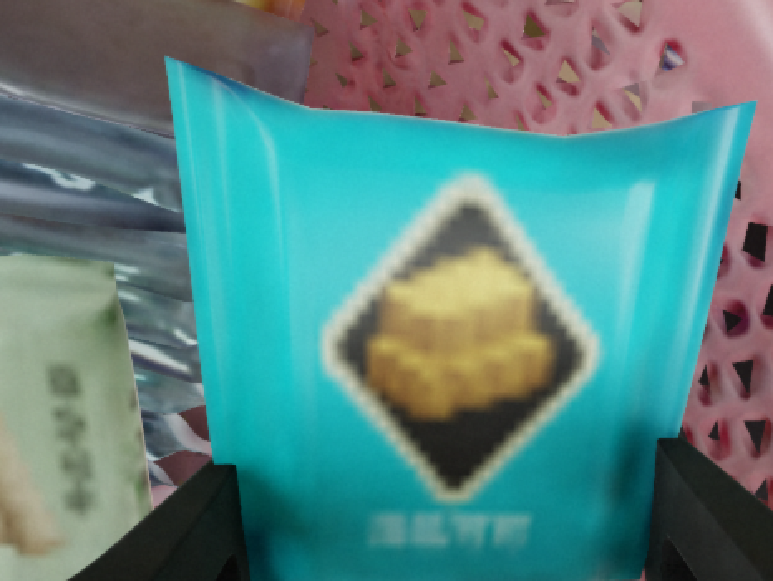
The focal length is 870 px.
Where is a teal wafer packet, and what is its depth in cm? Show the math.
Pixel: (384, 359)
Edge pixels: (195, 322), (696, 359)
Apparent span = √((696 - 195)² + (359 - 322)²) = 502 px
Physical span ≈ 6.0 cm
Distance from the camera = focal length × physical span / apparent span = 870 × 6.0 / 502 = 10.4 cm
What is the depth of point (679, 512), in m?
0.10
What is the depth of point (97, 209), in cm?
19.2
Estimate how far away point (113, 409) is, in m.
0.19
